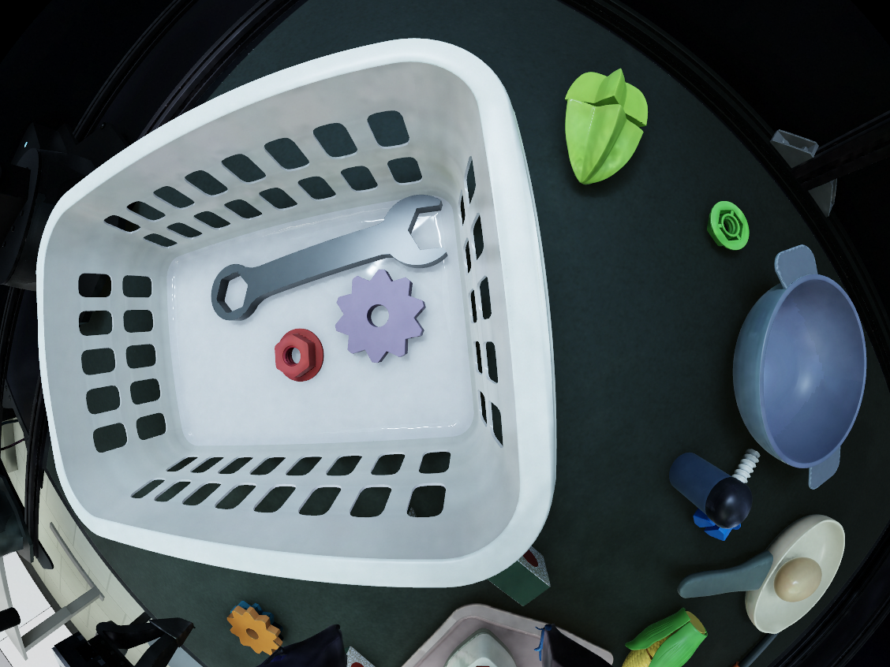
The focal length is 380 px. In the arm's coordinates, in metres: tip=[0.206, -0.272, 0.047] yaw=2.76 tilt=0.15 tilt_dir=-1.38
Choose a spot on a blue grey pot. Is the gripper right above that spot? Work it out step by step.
Blue grey pot: at (809, 378)
Spot straight below the gripper: (449, 570)
Error right in the image ≈ 0.261 m
Error up in the image ≈ 0.056 m
Image right, in the arm's axes = (cos(yaw), sin(yaw)) = (cos(2.76), sin(2.76)) = (-0.928, 0.372)
Image up, in the arm's axes = (-sin(yaw), cos(yaw)) = (-0.372, -0.928)
Move = error right · image right + error up · image up = 0.261 · (-0.928, 0.372) + 0.056 · (-0.372, -0.928) = (-0.263, 0.045) m
Goal = tip + move = (0.206, -0.272) + (-0.263, 0.045) = (-0.057, -0.227) m
Distance to move = √((-0.263)² + 0.045²) = 0.267 m
Lined up (within 0.02 m)? 0.267 ≥ 0.02, so no
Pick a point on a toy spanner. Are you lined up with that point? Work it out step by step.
Toy spanner: at (287, 273)
Spot straight below the gripper: (449, 570)
Error right in the image ≈ -0.107 m
Error up in the image ≈ 0.117 m
Image right, in the arm's axes = (cos(yaw), sin(yaw)) = (cos(2.76), sin(2.76)) = (-0.928, 0.372)
Image up, in the arm's axes = (-sin(yaw), cos(yaw)) = (-0.372, -0.928)
Move = error right · image right + error up · image up = -0.107 · (-0.928, 0.372) + 0.117 · (-0.372, -0.928) = (0.056, -0.148) m
Goal = tip + move = (0.206, -0.272) + (0.056, -0.148) = (0.262, -0.420) m
Distance to move = √(0.056² + (-0.148)²) = 0.158 m
Lined up (within 0.02 m)? 0.158 ≥ 0.02, so no
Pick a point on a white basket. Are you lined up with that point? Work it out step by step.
White basket: at (435, 95)
Spot straight below the gripper: (449, 570)
Error right in the image ≈ -0.007 m
Error up in the image ≈ 0.172 m
Image right, in the arm's axes = (cos(yaw), sin(yaw)) = (cos(2.76), sin(2.76)) = (-0.928, 0.372)
Image up, in the arm's axes = (-sin(yaw), cos(yaw)) = (-0.372, -0.928)
Move = error right · image right + error up · image up = -0.007 · (-0.928, 0.372) + 0.172 · (-0.372, -0.928) = (-0.057, -0.162) m
Goal = tip + move = (0.206, -0.272) + (-0.057, -0.162) = (0.149, -0.434) m
Distance to move = √((-0.057)² + (-0.162)²) = 0.172 m
Lined up (within 0.02 m)? 0.172 ≥ 0.02, so no
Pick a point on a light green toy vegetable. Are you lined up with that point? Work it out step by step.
Light green toy vegetable: at (595, 145)
Spot straight below the gripper: (449, 570)
Error right in the image ≈ 0.074 m
Error up in the image ≈ 0.187 m
Image right, in the arm's axes = (cos(yaw), sin(yaw)) = (cos(2.76), sin(2.76)) = (-0.928, 0.372)
Image up, in the arm's axes = (-sin(yaw), cos(yaw)) = (-0.372, -0.928)
Move = error right · image right + error up · image up = 0.074 · (-0.928, 0.372) + 0.187 · (-0.372, -0.928) = (-0.138, -0.146) m
Goal = tip + move = (0.206, -0.272) + (-0.138, -0.146) = (0.068, -0.418) m
Distance to move = √((-0.138)² + (-0.146)²) = 0.201 m
Lined up (within 0.02 m)? 0.201 ≥ 0.02, so no
